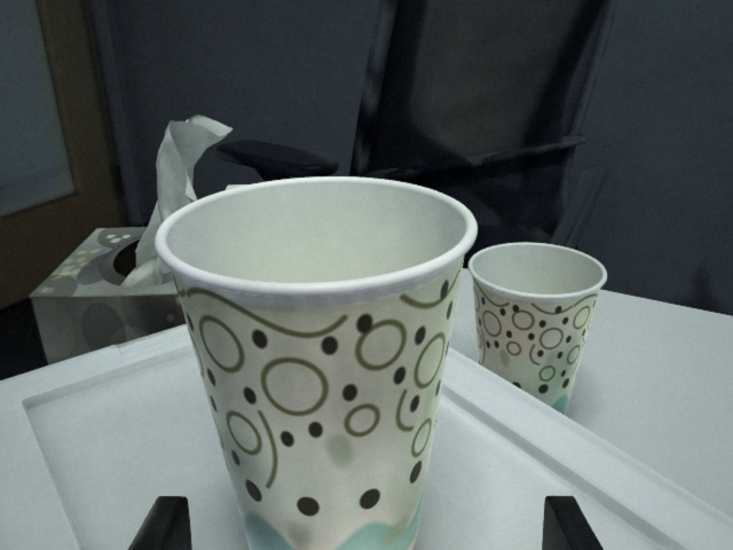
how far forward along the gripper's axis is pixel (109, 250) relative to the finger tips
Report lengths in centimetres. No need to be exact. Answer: 27 cm
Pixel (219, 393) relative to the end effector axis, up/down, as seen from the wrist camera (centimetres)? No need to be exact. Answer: up 3 cm
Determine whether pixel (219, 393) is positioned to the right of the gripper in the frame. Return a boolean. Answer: false
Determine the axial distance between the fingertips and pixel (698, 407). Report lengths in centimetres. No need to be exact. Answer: 29 cm
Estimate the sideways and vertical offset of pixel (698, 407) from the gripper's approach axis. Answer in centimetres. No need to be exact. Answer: right 24 cm, down 10 cm
